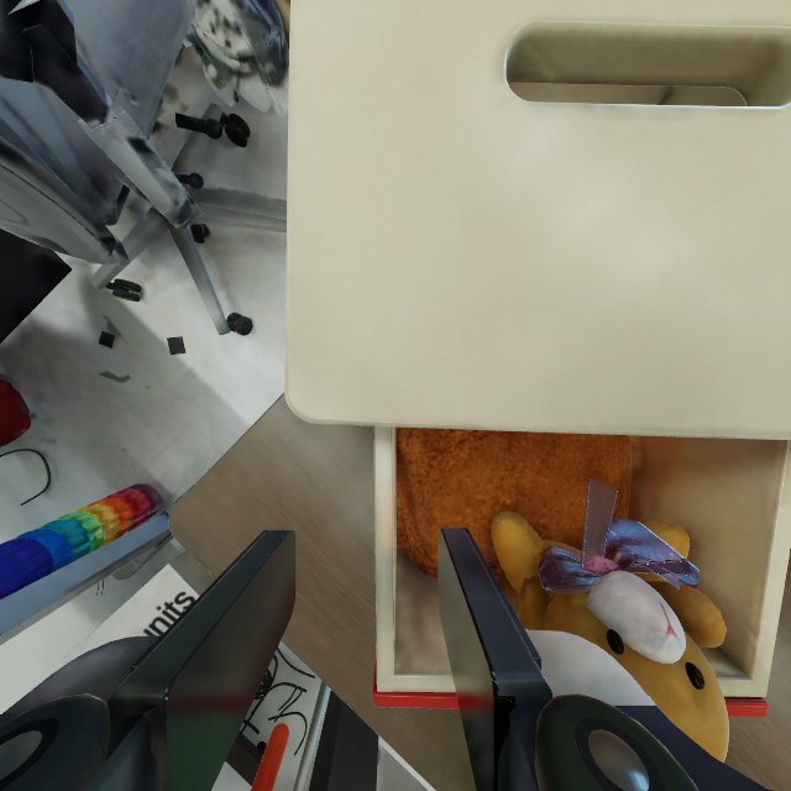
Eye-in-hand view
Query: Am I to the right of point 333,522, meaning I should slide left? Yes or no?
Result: yes
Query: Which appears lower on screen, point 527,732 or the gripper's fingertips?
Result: point 527,732
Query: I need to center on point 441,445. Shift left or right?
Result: right
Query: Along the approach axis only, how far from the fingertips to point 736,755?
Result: 0.101 m
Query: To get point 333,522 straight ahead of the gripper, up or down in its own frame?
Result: down
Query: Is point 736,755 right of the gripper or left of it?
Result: right
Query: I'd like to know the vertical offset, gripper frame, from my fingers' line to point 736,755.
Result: down by 0.190 m
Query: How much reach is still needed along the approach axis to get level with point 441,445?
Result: 0.042 m
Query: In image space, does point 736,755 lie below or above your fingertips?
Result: below
